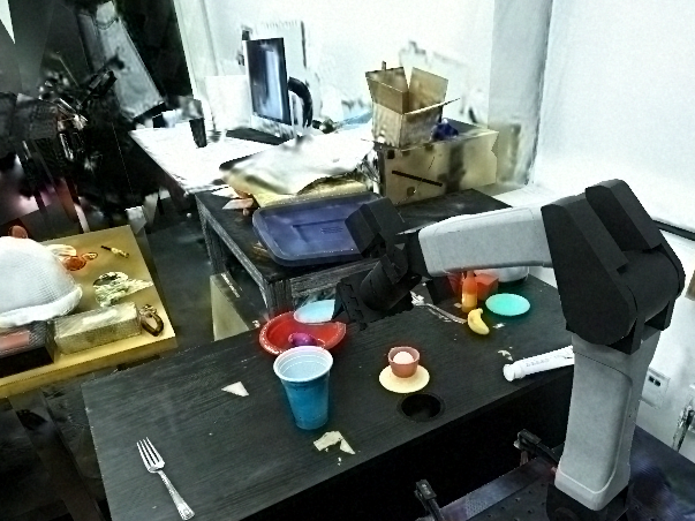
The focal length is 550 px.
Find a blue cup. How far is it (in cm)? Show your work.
Location: (302, 397)
Edge pixels: (296, 347), (326, 421)
Size in the image = sqrt((326 - 296)**2 + (421 - 347)**2) = 80 px
Real size ~ 14.1 cm
Distance from the camera = focal length * real size / size in the image = 550 * 14.1 / 80 = 96.9 cm
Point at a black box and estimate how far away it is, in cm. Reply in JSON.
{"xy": [4, 352], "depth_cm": 109.0}
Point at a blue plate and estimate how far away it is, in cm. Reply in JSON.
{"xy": [326, 307], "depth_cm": 94.5}
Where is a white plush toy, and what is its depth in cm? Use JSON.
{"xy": [8, 280], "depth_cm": 114.5}
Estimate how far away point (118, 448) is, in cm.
94.6
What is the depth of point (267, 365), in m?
1.130
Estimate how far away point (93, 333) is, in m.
1.156
